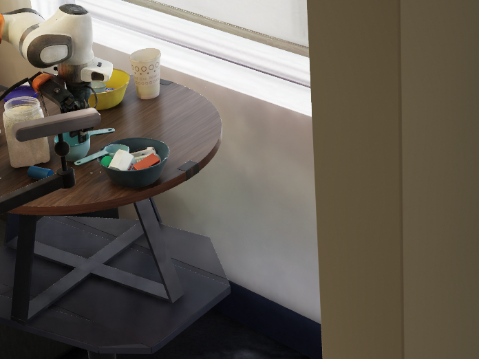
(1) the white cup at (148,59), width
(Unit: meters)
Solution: 0.07 m
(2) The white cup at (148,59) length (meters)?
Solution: 0.14 m
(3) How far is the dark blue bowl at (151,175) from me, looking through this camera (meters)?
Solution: 3.24 m
